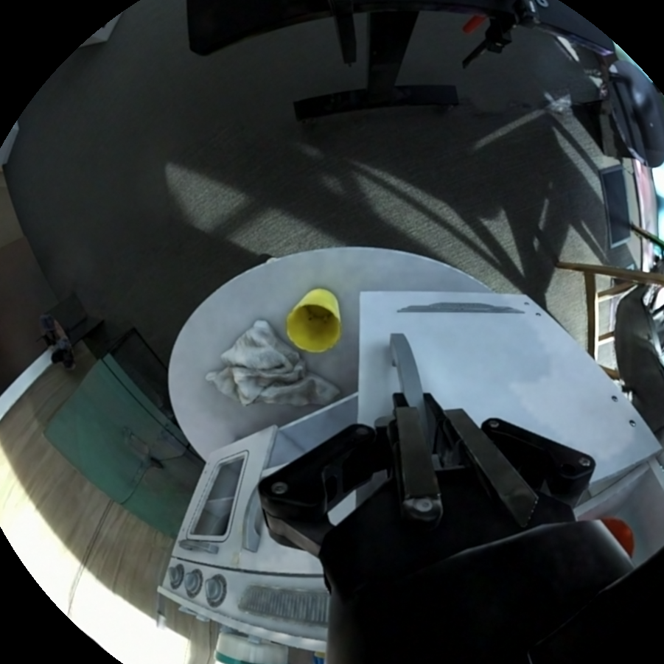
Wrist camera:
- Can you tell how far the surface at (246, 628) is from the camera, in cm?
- Around 17.3 centimetres.
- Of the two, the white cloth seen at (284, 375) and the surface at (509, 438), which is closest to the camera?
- The nearer one is the surface at (509, 438).
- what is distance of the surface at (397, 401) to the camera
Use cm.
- It's about 14.5 centimetres away.
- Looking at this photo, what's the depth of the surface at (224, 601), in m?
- It's about 0.225 metres away.
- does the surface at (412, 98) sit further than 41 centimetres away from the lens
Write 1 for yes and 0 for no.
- 1
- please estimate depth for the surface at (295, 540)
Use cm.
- I'd say 7.0 centimetres.
